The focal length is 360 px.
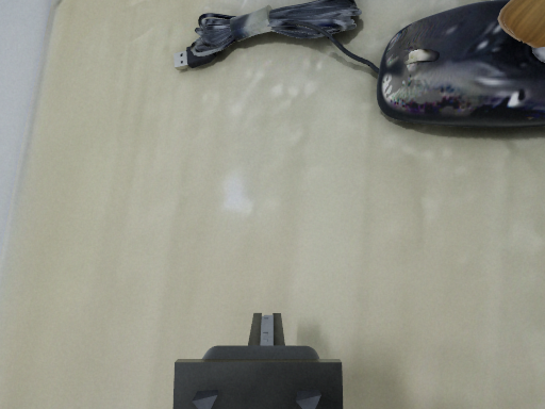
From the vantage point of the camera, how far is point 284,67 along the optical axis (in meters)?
0.244

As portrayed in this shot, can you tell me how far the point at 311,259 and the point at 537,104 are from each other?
139 millimetres

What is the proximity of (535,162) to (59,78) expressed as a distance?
361 millimetres

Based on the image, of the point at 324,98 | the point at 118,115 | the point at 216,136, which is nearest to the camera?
the point at 324,98

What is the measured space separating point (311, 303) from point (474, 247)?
9.6 centimetres

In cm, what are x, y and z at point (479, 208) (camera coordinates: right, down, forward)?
(11.3, 0.2, 19.5)

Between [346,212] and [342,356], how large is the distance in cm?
8.4

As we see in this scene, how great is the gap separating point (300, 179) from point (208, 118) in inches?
3.35

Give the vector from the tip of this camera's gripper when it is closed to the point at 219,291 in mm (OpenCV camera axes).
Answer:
(-33, 4, 80)

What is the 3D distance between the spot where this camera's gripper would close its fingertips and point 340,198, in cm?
9.6

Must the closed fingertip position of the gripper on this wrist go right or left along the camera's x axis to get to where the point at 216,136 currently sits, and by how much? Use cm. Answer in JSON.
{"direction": "left", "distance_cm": 3.8}

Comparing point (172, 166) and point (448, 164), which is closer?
point (448, 164)

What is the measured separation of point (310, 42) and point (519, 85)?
13.0 cm

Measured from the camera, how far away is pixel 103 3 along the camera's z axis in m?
0.308

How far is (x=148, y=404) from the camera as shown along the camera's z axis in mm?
242

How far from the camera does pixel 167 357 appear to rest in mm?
243

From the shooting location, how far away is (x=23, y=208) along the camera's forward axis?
0.996 ft

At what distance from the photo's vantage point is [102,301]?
0.872 ft

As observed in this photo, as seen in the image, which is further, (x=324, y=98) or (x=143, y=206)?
(x=143, y=206)

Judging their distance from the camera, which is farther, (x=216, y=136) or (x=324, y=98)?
(x=216, y=136)

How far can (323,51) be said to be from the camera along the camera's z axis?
23.7 cm

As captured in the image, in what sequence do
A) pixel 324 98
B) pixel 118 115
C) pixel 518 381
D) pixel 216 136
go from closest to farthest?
pixel 518 381 < pixel 324 98 < pixel 216 136 < pixel 118 115

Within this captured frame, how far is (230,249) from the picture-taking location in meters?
0.239

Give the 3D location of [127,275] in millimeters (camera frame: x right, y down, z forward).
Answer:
(-107, 52, 262)

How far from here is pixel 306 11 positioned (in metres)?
0.222

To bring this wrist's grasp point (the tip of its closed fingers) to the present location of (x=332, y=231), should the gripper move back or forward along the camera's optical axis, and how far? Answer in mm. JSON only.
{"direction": "forward", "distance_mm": 61}

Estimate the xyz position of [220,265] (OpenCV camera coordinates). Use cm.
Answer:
(-3.5, 4.1, 24.0)
